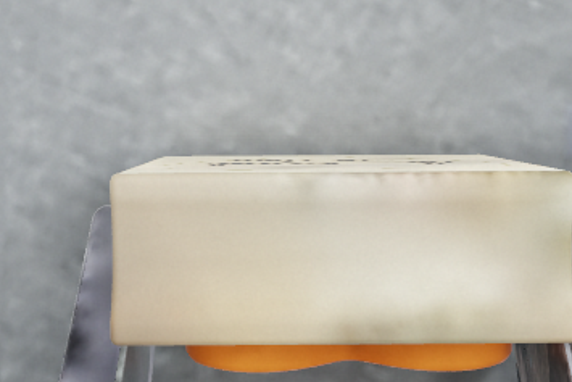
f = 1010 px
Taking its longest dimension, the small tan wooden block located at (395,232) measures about 5.0 cm.
